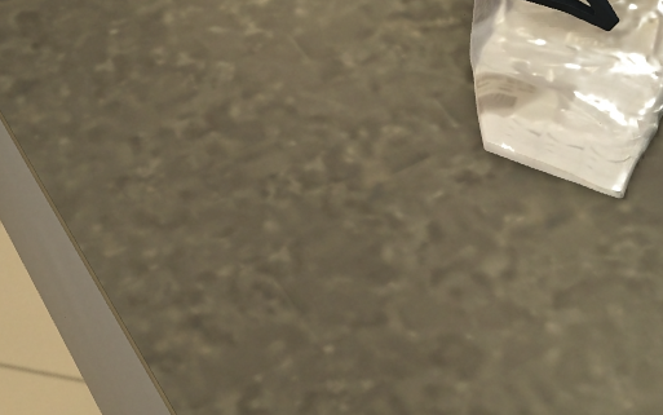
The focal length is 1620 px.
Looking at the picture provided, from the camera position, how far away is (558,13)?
3.671 ft

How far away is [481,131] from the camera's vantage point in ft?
3.495

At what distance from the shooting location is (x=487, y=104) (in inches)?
42.27

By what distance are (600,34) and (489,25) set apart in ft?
0.249

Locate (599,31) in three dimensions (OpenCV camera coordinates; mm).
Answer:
(182, -120, 1108)

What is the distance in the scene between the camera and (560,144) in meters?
1.053

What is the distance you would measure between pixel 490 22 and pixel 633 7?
0.325ft

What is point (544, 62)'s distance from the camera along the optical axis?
1.096m

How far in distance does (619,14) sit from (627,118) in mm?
89

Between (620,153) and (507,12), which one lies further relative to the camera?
(507,12)

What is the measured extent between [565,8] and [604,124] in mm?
84

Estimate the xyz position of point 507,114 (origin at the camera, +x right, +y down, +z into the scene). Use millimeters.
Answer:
(116, -61, 1066)

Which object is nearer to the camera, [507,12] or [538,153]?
[538,153]

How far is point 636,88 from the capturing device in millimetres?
1076

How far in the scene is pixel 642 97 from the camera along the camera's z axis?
1072mm

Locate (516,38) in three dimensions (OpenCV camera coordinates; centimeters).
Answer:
(12.6, -11.6, 111.1)

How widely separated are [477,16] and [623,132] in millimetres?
140

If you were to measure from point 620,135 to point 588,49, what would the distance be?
7.6 centimetres

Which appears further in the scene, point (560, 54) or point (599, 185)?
point (560, 54)

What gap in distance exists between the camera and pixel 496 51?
3.631ft

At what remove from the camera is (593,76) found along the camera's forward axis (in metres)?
1.084
